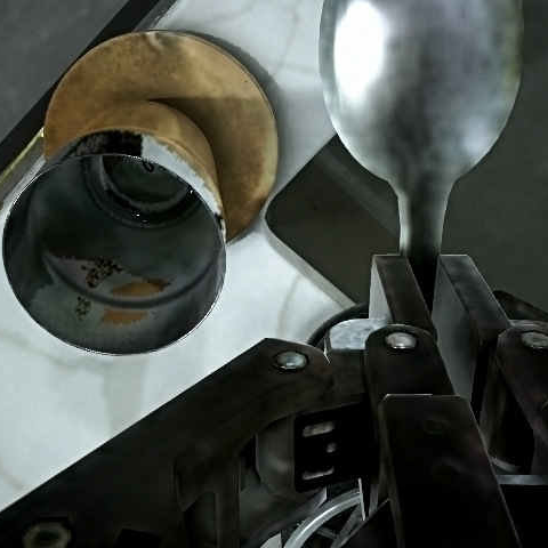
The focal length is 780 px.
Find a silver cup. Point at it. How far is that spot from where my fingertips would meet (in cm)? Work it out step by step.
Where the fingertips would meet: at (414, 296), depth ~ 17.2 cm
Silver cup: at (101, 288), depth ~ 28.7 cm
Ahead = object depth - fingertip depth = 28.7 - 17.2 = 11.5 cm
Right of the fingertips ~ -9.6 cm
Down from the fingertips ~ 0.0 cm
Total distance = sqrt(ahead**2 + right**2 + down**2) = sqrt(11.5**2 + (-9.6)**2 + 0.0**2) = 15.0 cm
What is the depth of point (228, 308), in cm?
37.0
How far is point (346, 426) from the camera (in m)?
0.12
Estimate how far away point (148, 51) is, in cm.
30.9
